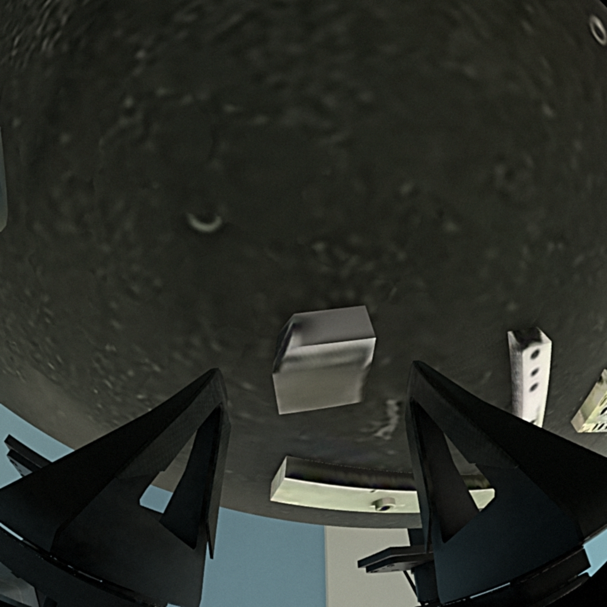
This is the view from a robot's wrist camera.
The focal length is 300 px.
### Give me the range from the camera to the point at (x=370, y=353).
Depth: 9.1 centimetres.

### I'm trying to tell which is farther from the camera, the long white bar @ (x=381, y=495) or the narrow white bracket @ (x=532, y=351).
the long white bar

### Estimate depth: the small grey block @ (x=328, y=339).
About 9.1 centimetres from the camera.

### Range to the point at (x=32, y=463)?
Depth: 18.6 centimetres.

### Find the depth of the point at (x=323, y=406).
It's 10.9 centimetres away.

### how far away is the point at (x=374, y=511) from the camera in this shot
Approximately 17.1 centimetres.

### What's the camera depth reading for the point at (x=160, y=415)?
It's 6.3 centimetres away.

